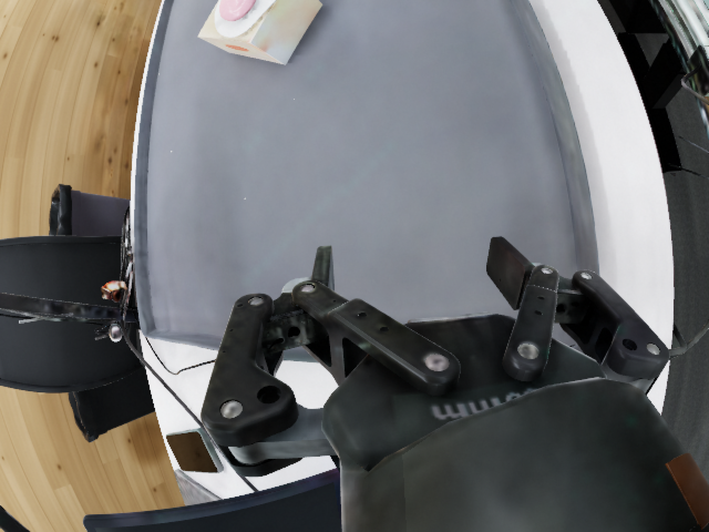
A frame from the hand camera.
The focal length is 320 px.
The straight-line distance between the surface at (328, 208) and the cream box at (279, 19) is twenty-two centimetres.
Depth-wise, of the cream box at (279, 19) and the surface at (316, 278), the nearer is the surface at (316, 278).
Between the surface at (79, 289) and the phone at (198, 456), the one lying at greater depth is the surface at (79, 289).
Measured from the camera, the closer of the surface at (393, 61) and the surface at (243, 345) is the surface at (243, 345).
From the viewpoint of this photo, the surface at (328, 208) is thirty centimetres away.
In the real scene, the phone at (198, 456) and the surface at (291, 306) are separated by fifty centimetres, point to point.
